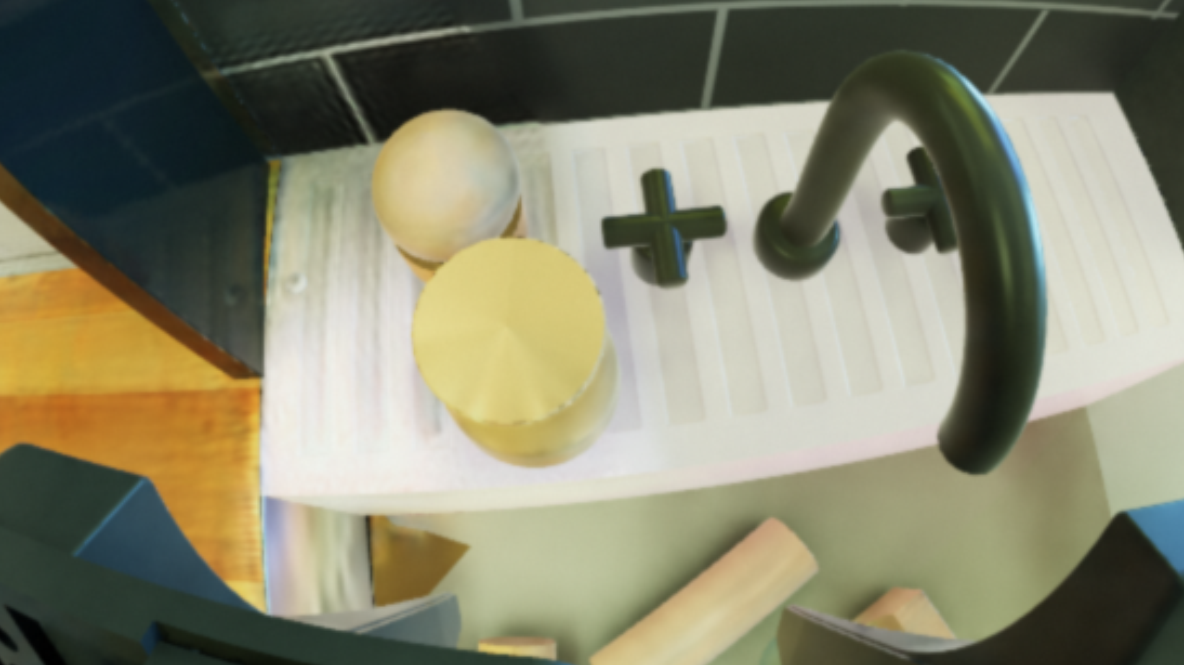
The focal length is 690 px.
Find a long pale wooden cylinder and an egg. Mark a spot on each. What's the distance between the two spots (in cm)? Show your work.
Long pale wooden cylinder: pixel (691, 631), depth: about 21.8 cm
Egg: pixel (442, 198), depth: about 16.6 cm
Offset across the image: about 16.3 cm
Depth offset = 21.8 - 16.6 = 5.2 cm
Total distance = sqrt(offset across the image^2 + depth offset^2) = sqrt(16.3^2 + 5.2^2) = 17.1 cm
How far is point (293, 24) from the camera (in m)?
0.167
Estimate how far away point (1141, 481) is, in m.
0.241
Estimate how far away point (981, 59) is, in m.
0.223
